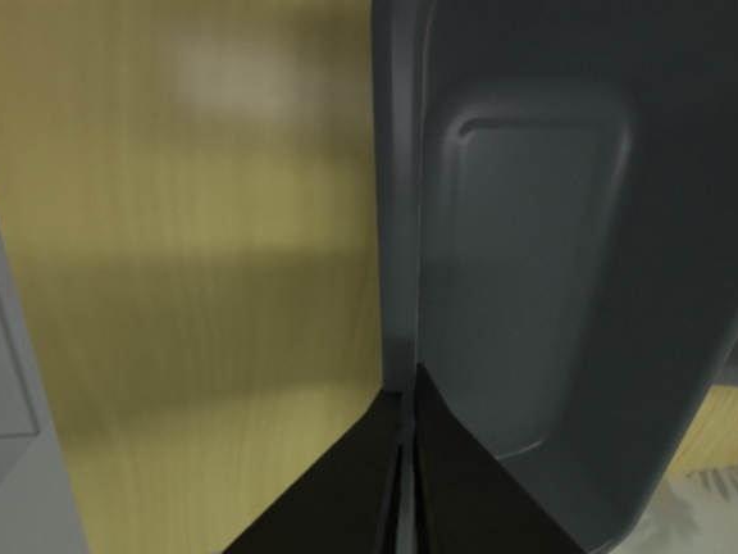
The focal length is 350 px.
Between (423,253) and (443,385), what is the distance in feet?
0.224

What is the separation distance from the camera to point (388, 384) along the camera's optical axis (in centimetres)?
8.7

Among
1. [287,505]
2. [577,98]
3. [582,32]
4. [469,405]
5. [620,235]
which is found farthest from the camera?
[469,405]

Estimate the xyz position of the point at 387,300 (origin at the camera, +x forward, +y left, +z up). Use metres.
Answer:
(0.076, -0.005, -0.005)

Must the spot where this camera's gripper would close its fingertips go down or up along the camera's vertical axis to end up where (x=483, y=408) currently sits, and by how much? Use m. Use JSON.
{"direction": "down", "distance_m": 0.034}

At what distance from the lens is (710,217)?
0.102 m

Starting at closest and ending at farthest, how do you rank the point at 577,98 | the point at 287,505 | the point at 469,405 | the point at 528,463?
the point at 287,505, the point at 577,98, the point at 469,405, the point at 528,463

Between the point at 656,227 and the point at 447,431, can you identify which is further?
the point at 656,227

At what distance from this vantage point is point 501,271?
13.5cm

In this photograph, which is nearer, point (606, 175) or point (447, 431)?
point (447, 431)

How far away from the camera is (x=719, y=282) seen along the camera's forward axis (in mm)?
103

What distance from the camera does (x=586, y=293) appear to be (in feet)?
0.484

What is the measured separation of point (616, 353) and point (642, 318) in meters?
0.022

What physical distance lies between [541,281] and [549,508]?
12.8 cm

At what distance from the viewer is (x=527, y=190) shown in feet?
0.397

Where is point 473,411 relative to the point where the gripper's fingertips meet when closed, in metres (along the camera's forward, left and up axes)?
(0.056, -0.039, -0.034)

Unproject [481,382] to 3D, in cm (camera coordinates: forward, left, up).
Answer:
(16.1, -5.5, -5.1)

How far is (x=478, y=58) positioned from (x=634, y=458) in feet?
0.587

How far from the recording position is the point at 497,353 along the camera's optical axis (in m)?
0.155

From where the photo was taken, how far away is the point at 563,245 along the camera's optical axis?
0.134 m

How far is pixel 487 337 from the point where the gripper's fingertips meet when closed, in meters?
0.054

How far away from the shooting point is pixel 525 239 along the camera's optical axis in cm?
13.0

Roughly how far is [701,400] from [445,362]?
3.95 inches

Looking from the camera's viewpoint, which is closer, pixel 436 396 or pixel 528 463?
pixel 436 396

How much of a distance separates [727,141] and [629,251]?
0.155ft

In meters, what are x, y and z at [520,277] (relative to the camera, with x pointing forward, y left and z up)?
(0.138, -0.064, 0.000)

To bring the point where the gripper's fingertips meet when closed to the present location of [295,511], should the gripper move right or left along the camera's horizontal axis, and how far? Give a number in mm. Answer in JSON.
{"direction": "left", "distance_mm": 24}
